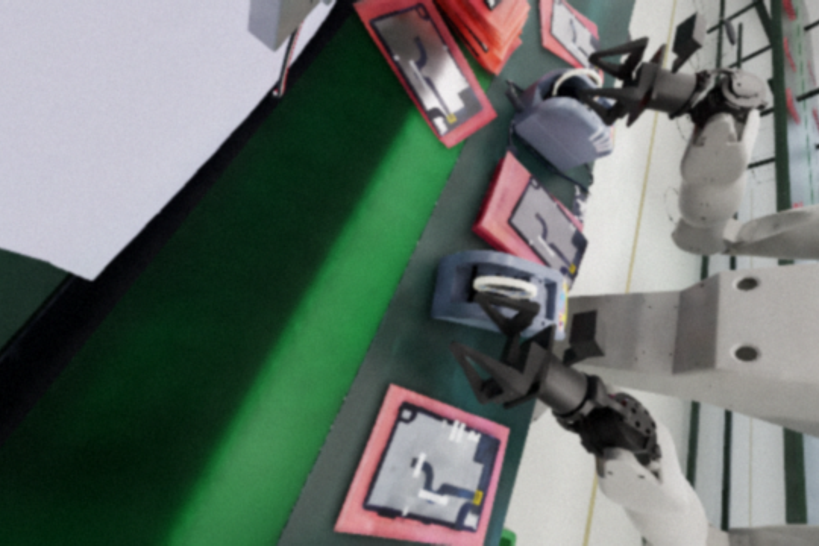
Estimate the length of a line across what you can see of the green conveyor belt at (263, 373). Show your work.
Physical span ≈ 30.3 cm
Opposite edges: (141, 274), (330, 427)
Apparent span = √((330 - 141)² + (427 - 274)²) = 243 px
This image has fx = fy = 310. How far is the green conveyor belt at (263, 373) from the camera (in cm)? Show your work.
Depth = focal length · physical span / apparent span = 310 · 30.3 / 243 = 38.7 cm
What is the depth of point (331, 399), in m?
0.44
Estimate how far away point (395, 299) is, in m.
0.51
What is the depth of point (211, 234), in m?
0.39
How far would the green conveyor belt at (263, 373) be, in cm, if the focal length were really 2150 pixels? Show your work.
Depth = focal length · physical span / apparent span = 2150 · 30.3 / 243 = 268.1 cm
